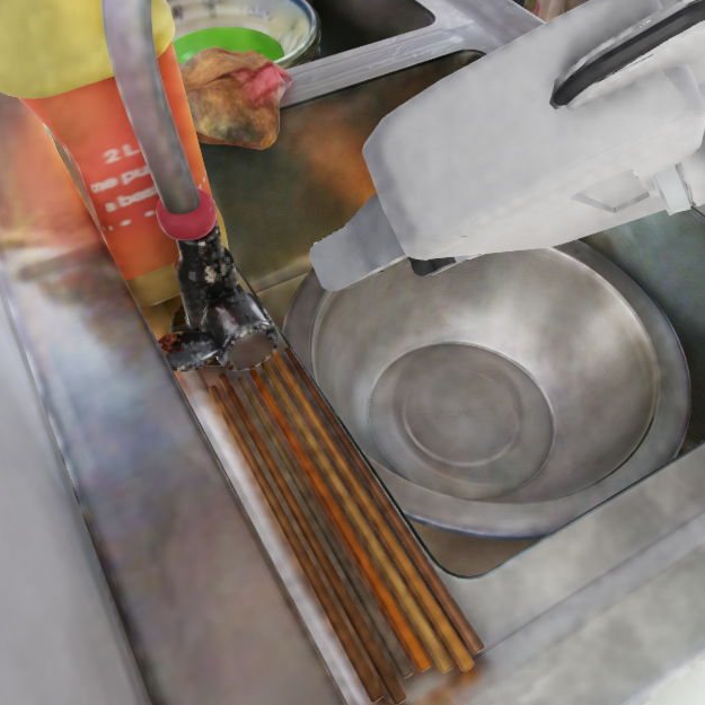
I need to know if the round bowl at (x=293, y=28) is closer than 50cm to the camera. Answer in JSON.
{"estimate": false}
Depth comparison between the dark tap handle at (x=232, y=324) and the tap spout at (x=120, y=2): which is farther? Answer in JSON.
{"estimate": "dark tap handle"}
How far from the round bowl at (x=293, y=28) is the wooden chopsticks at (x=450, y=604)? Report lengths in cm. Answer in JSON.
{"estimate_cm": 75.1}
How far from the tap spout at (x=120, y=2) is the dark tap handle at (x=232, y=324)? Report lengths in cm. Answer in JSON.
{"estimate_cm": 15.6}
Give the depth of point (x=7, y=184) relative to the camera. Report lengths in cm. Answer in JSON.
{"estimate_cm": 34.1}
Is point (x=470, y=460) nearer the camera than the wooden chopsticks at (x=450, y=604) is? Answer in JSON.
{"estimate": false}
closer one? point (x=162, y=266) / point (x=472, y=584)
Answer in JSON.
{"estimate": "point (x=472, y=584)"}
